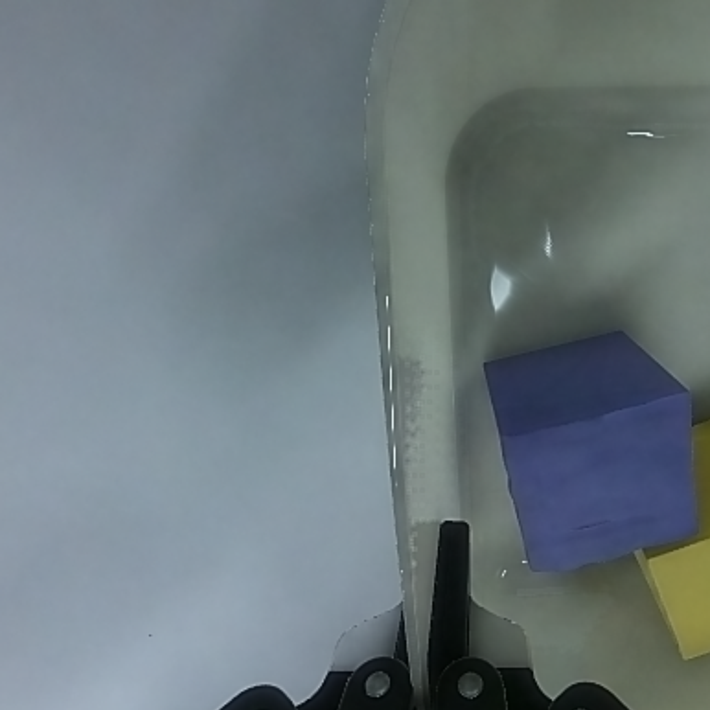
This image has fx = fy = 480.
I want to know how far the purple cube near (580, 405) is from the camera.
~5.4 inches.
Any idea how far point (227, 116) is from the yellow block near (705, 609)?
~10.3 inches.
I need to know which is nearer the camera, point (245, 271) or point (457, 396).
Point (457, 396).
